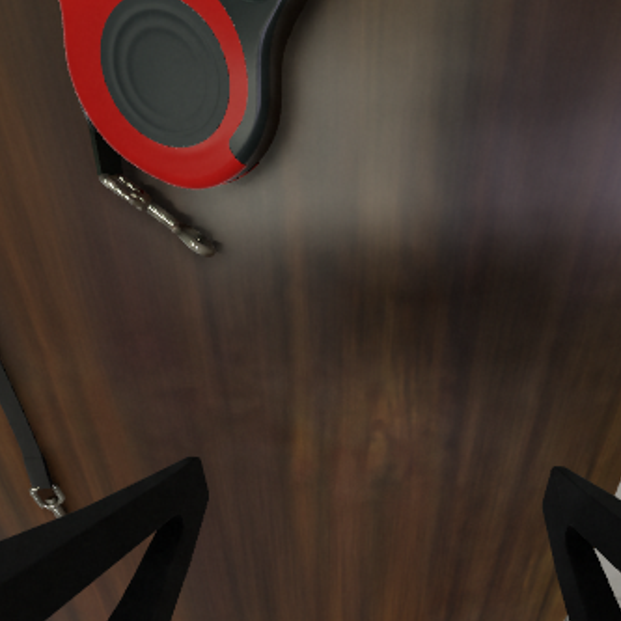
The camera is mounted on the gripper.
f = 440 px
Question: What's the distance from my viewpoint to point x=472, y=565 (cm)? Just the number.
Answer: 28.5

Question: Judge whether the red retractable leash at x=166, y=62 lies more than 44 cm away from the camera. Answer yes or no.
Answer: no

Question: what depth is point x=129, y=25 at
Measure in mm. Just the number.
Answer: 185

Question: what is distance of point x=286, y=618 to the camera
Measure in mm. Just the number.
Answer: 334

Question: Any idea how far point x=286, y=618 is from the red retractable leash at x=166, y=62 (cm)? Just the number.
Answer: 37.6

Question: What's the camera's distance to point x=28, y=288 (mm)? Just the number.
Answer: 267

